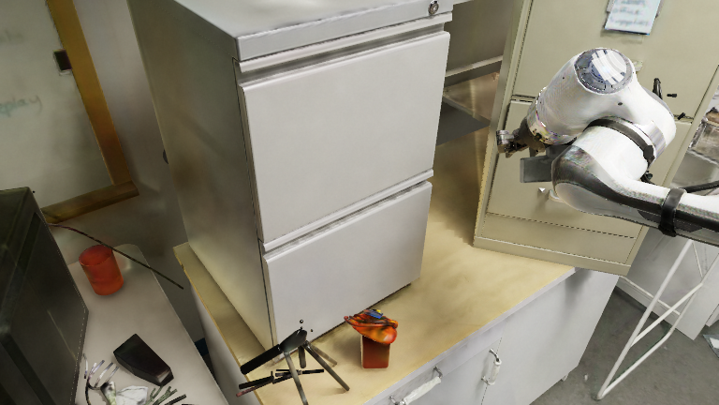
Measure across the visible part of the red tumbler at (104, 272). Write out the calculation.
Actual span ≈ 14.4 cm
Endpoints: (91, 246), (114, 292)
Span in the image = √((114 − 91)² + (292 − 246)²) = 51 px
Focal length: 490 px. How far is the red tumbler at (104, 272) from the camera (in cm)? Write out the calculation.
Distance from the camera = focal length × actual span / span in the image = 490 × 14.4 / 51 = 138.4 cm
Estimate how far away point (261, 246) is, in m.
0.81
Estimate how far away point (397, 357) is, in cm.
104.1
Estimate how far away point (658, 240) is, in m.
2.18
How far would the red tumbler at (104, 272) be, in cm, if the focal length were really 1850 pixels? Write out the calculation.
Distance from the camera = focal length × actual span / span in the image = 1850 × 14.4 / 51 = 522.4 cm
